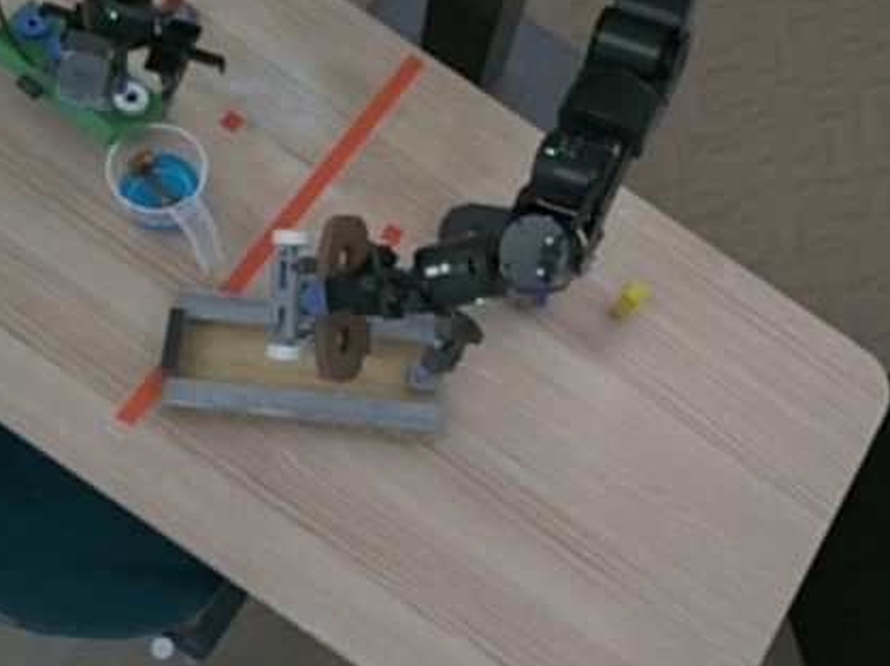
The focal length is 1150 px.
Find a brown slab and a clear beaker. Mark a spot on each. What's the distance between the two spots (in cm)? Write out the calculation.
Brown slab: at (337, 237), depth ≈ 96.3 cm
Clear beaker: at (182, 152), depth ≈ 114.2 cm
Gap in the image plane ≈ 20.3 cm
Depth gap = 114.2 − 96.3 = 17.9 cm
Total distance = √(gap in the image plane² + depth gap²) = √(20.3² + 17.9²) = 27.1 cm
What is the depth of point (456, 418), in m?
1.165
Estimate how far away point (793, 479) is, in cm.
122.1
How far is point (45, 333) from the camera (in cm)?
110.6
